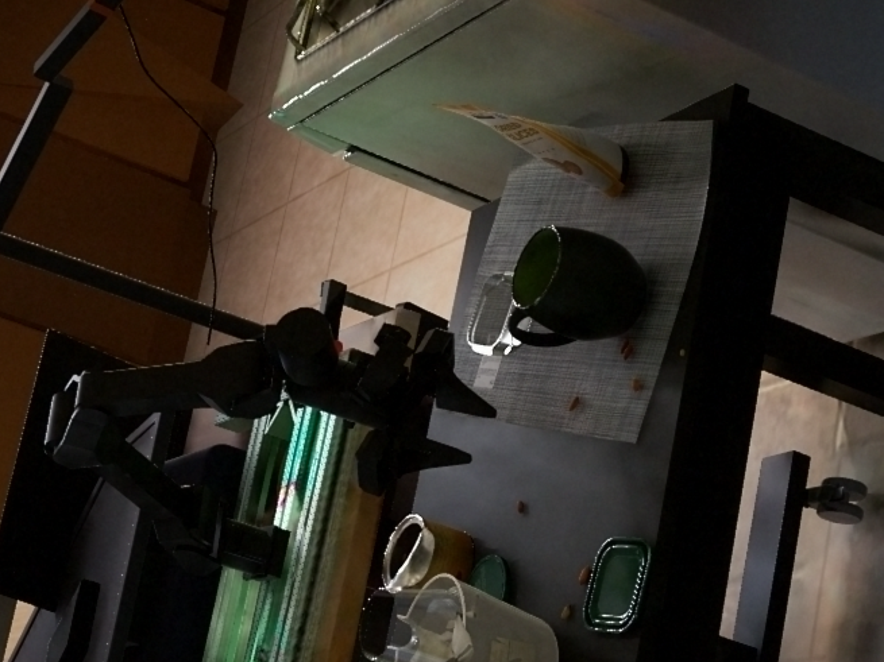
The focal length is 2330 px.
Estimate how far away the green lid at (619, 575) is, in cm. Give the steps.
Real size ≈ 9.0 cm
Opposite edges: (606, 632), (629, 538)
Size in the image = sqrt((629 - 606)^2 + (632 - 538)^2) = 97 px
Depth = focal length * real size / size in the image = 2330 * 9.0 / 97 = 216.2 cm
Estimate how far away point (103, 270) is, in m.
2.993
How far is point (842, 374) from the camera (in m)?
2.829
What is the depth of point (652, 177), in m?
2.331
